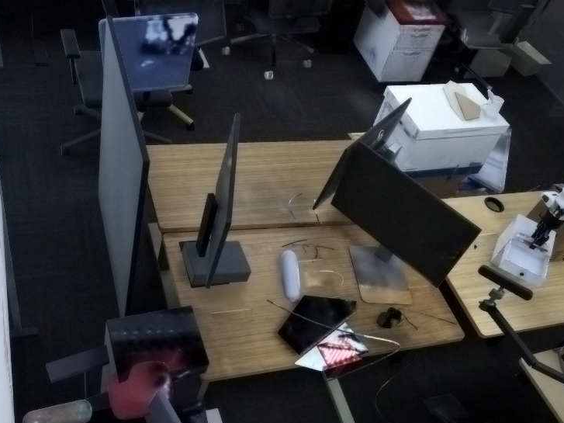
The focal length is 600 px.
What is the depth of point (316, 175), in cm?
270.0
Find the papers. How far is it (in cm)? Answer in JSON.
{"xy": [313, 355], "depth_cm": 212.4}
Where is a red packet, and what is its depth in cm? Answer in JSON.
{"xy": [344, 353], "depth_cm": 214.7}
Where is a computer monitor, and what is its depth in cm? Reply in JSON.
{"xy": [405, 225], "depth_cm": 219.8}
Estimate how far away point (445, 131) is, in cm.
272.5
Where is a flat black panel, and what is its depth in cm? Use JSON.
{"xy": [311, 306], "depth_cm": 222.4}
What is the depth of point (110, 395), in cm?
186.8
